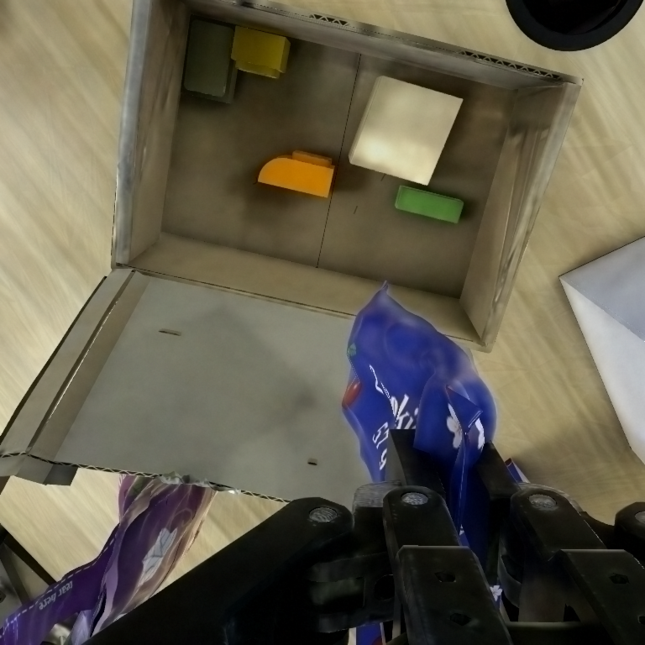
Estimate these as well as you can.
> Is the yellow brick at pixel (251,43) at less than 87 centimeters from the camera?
Yes.
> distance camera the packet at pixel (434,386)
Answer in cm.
14.1 centimeters.
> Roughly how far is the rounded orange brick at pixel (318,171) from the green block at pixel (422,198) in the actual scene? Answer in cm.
7.6 centimeters.
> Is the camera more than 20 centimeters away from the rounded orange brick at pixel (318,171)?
Yes.
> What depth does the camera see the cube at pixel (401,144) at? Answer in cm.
38.4 centimeters.
